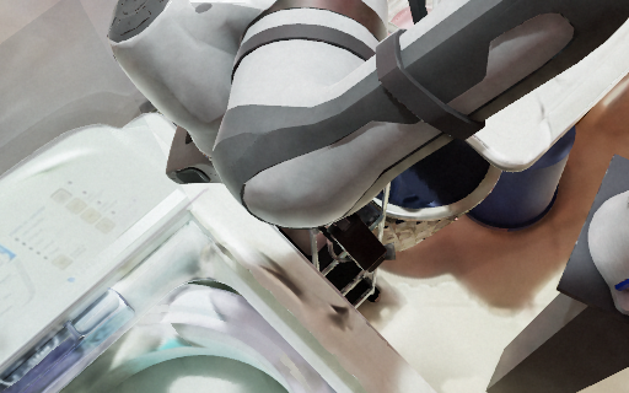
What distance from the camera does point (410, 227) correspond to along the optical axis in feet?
4.600

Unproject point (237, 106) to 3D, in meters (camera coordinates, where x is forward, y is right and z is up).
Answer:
(0.414, -0.044, 0.052)

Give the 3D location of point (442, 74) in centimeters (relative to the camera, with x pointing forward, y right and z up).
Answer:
(34.2, 6.0, 5.8)

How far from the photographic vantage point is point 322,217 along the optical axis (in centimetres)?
42.5

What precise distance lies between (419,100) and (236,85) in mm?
129

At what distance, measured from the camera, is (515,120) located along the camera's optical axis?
3.560 ft

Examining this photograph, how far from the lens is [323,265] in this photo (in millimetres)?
1290

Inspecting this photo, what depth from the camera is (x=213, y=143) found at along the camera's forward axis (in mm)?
529

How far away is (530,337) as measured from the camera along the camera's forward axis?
138.4 centimetres

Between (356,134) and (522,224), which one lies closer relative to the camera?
(356,134)

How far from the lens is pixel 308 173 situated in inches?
15.52

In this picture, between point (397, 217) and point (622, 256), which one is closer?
point (622, 256)

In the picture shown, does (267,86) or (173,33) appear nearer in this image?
(267,86)

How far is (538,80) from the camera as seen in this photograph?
34.7 cm

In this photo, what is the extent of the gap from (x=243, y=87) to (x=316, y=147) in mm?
68

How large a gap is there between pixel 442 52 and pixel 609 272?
608 millimetres

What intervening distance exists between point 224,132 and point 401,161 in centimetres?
10.2
